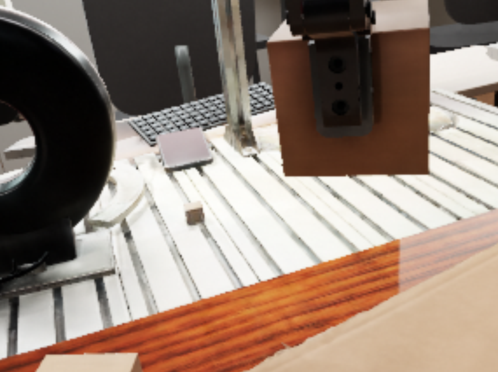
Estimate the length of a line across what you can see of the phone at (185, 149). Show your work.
True size ≈ 7.0 cm
Endpoints: (160, 155), (207, 144)
Size in the image = √((207 − 160)² + (155 − 144)²) = 48 px
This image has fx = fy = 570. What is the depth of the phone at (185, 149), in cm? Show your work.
Distance = focal length × true size / size in the image = 570 × 7.0 / 48 = 83.1 cm
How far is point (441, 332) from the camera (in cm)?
41.8
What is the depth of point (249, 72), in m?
1.68
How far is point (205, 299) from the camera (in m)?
0.50
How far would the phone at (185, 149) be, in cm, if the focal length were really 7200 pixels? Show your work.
Distance = focal length × true size / size in the image = 7200 × 7.0 / 48 = 1050.0 cm
